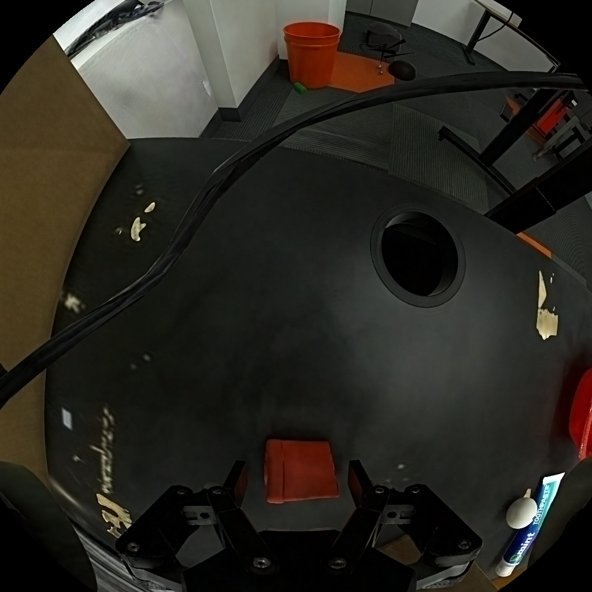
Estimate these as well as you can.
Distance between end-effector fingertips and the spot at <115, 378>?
16.2 centimetres.
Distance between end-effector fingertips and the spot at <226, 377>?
8.4 centimetres.
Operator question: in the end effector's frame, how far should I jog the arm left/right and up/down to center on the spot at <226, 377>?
Left 4.9 centimetres, then up 6.7 centimetres.
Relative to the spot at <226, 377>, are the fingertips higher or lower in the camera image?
Lower.
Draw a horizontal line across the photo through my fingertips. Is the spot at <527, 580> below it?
Yes.
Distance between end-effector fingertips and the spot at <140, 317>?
16.4 centimetres.
